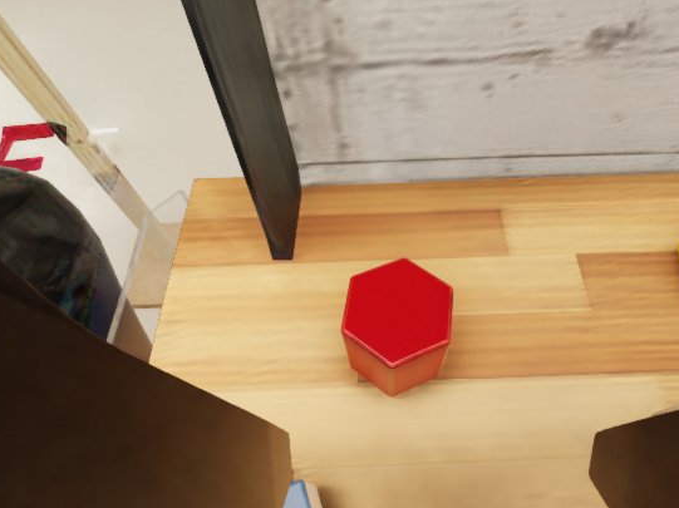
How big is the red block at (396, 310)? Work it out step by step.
Real size ≈ 5.4 cm
Edge pixels: (392, 397), (400, 258)
Size in pixels = √((400 − 392)² + (397 − 258)²) = 139 px
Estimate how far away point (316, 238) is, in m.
0.213
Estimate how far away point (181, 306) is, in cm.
19.6
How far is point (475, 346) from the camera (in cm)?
18.7
